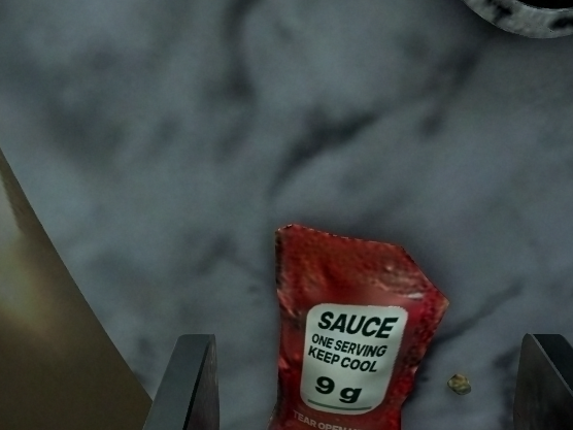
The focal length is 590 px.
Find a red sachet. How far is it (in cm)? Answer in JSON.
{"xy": [364, 302], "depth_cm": 13.6}
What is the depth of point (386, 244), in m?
0.13
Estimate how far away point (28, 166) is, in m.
0.13
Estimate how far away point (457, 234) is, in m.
0.13
